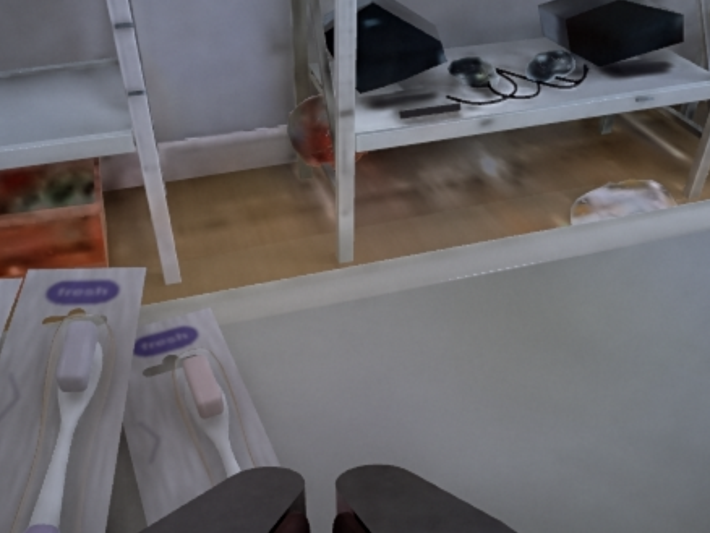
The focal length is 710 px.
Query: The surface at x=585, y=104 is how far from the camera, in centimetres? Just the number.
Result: 190.4
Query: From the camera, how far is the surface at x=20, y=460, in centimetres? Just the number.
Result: 21.4
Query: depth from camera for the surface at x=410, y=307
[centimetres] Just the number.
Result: 30.5
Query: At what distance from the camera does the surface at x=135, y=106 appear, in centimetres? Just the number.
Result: 157.8
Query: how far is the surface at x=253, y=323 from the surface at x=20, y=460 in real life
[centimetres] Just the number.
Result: 10.7
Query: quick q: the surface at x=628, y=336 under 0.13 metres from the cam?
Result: No.
